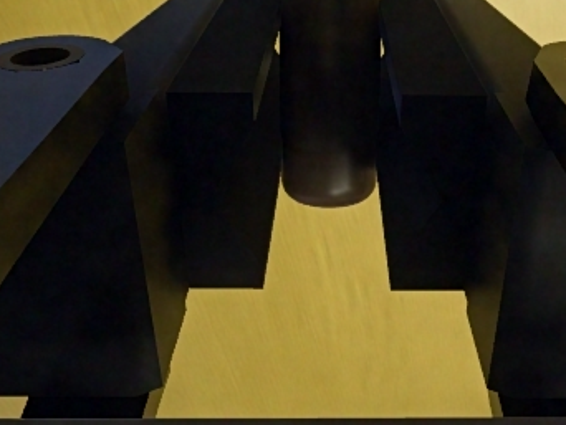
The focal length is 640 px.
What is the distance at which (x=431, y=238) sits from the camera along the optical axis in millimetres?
62

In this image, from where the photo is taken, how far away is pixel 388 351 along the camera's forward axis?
0.268 metres

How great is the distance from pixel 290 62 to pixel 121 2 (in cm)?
12.6

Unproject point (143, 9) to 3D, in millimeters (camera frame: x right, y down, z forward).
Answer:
(-42, -61, 192)

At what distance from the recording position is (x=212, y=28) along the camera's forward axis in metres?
0.072

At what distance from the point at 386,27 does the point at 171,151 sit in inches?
1.18

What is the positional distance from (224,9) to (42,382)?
0.047 metres

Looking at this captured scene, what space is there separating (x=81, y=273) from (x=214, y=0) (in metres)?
0.043

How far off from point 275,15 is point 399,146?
22 millimetres

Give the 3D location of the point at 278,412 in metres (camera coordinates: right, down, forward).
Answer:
(-0.001, 0.087, 0.294)

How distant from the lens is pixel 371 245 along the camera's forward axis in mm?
237

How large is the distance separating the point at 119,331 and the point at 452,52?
0.041 meters

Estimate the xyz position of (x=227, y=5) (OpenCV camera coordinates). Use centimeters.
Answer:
(-0.7, -2.6, 8.1)

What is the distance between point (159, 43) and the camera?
0.212ft

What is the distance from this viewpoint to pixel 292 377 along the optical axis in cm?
28.1

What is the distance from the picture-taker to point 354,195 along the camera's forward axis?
0.087 meters

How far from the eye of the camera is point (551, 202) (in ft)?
0.146

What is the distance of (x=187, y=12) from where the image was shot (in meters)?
0.075
